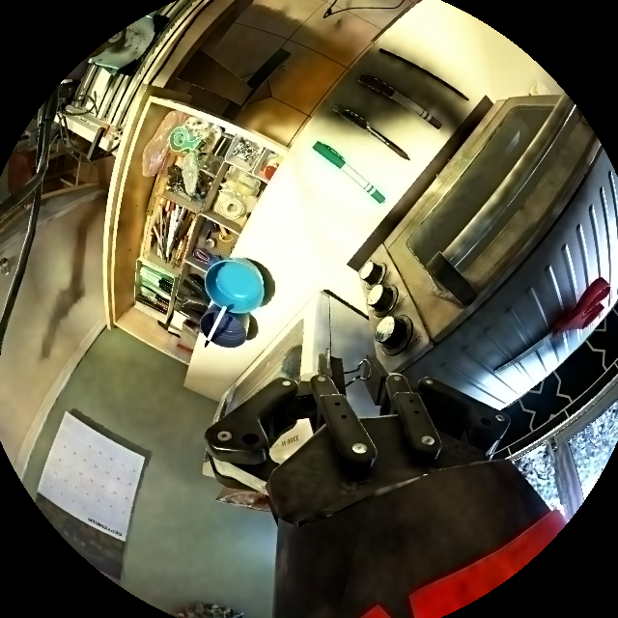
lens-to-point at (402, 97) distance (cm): 22
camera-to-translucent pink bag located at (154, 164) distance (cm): 39
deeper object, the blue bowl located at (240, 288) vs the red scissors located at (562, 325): blue bowl
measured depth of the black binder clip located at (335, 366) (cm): 16
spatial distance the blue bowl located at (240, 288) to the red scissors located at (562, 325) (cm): 53
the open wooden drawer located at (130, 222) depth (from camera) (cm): 49
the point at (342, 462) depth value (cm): 6
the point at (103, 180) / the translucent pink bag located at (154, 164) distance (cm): 141
